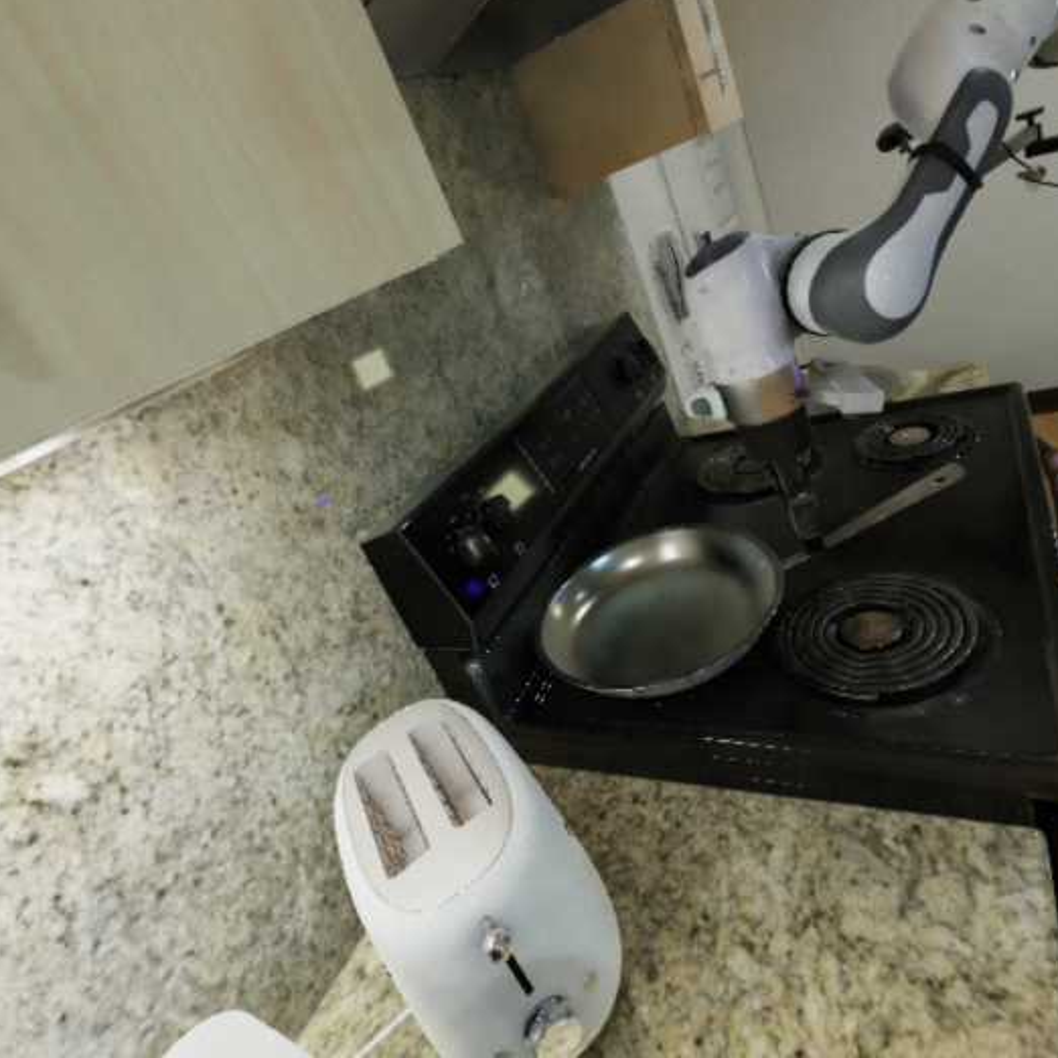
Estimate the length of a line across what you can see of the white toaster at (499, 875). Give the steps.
Actual span ≈ 17.1 cm
Edges: (377, 952), (571, 831)
Span in pixels = √((571 - 377)² + (952 - 831)²) = 229 px
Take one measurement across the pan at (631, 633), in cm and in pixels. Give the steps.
Actual span ≈ 30.8 cm
Edges: (537, 653), (784, 571)
Span in pixels = √((784 - 537)² + (653 - 571)²) = 260 px
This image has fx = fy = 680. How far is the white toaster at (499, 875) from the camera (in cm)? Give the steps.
Depth = focal length × actual span / span in pixels = 680 × 17.1 / 229 = 50.8 cm
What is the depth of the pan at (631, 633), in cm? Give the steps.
Depth = focal length × actual span / span in pixels = 680 × 30.8 / 260 = 80.6 cm
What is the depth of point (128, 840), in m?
0.55
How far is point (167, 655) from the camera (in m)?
0.59
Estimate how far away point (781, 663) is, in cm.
73.7
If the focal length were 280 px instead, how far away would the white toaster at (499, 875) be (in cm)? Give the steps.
Depth = focal length × actual span / span in pixels = 280 × 17.1 / 229 = 20.9 cm
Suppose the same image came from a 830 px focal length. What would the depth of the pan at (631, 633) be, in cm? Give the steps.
Depth = focal length × actual span / span in pixels = 830 × 30.8 / 260 = 98.3 cm
